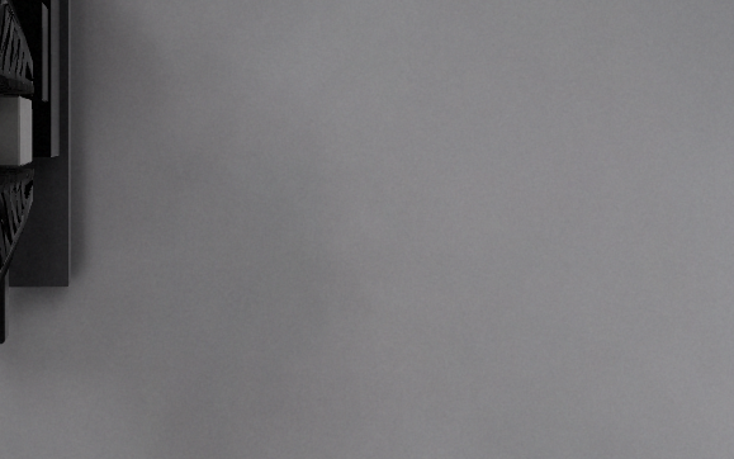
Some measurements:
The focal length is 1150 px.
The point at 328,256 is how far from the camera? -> ~41.0 centimetres.
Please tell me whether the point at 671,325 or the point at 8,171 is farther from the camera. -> The point at 671,325.
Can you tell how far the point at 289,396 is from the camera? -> ~41.1 centimetres.
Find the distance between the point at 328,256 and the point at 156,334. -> ~6.6 centimetres.
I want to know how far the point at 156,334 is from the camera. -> ~40.0 centimetres.
